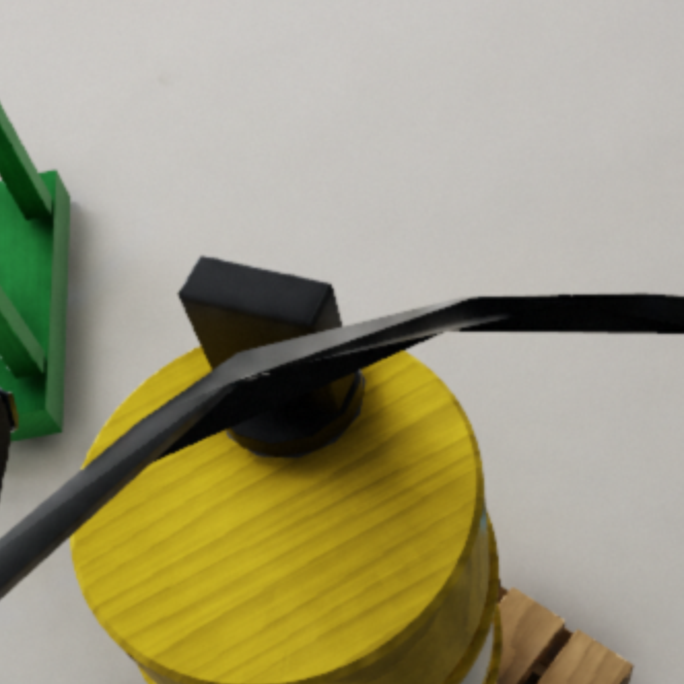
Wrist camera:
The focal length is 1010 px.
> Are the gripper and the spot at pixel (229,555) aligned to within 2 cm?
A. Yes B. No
B
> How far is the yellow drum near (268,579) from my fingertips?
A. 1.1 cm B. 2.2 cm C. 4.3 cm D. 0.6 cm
C
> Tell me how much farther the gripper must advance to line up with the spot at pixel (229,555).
1.7 cm
